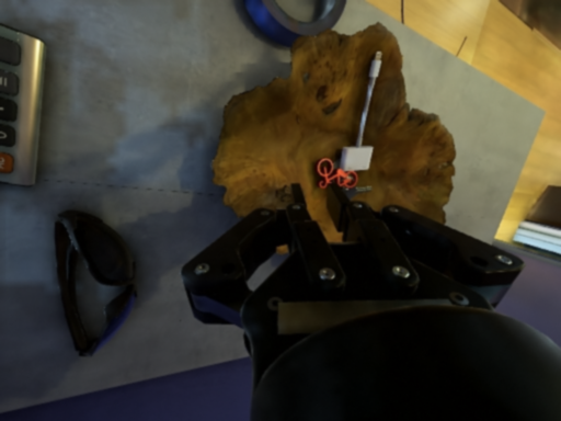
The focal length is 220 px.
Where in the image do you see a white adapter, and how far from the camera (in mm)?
[362, 162], 255 mm

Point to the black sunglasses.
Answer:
(112,261)

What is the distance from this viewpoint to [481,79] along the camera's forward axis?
1.092 feet

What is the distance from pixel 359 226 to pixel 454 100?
35.4 cm

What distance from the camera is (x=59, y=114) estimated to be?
16.4cm

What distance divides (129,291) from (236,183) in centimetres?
14.0

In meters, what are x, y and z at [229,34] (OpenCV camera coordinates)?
(-0.045, -0.155, 0.192)

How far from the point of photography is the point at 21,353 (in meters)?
0.196

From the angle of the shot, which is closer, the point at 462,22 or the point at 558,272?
the point at 558,272

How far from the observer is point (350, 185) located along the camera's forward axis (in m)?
0.257

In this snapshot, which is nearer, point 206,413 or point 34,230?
point 34,230

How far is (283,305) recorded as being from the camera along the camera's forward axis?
68mm

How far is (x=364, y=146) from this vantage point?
0.254 metres

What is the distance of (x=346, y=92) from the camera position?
219mm

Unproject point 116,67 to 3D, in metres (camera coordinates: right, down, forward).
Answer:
(-0.127, -0.111, 0.169)

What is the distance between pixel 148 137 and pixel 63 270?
132mm

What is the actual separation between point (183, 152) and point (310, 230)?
0.525ft

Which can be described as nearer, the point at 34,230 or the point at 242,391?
the point at 34,230

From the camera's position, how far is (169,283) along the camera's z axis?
9.09 inches
